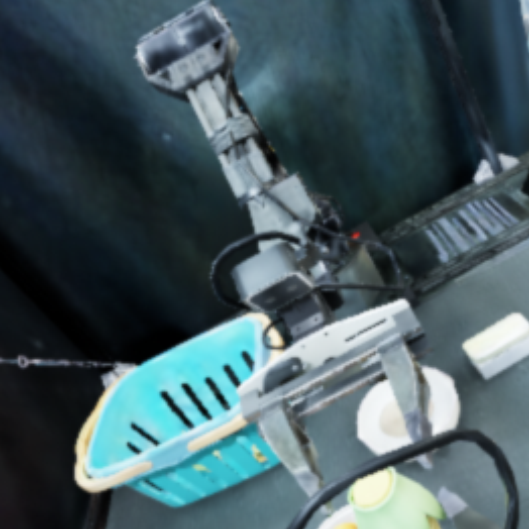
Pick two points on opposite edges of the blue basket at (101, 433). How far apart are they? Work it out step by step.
Actual span ≈ 19.7 cm
Edges: (153, 357), (213, 492)
Span in the image = √((213 - 153)² + (492 - 357)²) = 148 px
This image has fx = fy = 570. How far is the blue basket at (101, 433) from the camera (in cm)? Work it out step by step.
Distance = focal length × actual span / span in the image = 570 × 19.7 / 148 = 75.9 cm
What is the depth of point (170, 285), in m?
0.970
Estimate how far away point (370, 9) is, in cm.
81.5
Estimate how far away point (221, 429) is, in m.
0.602
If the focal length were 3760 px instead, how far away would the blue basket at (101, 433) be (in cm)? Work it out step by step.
Distance = focal length × actual span / span in the image = 3760 × 19.7 / 148 = 500.5 cm
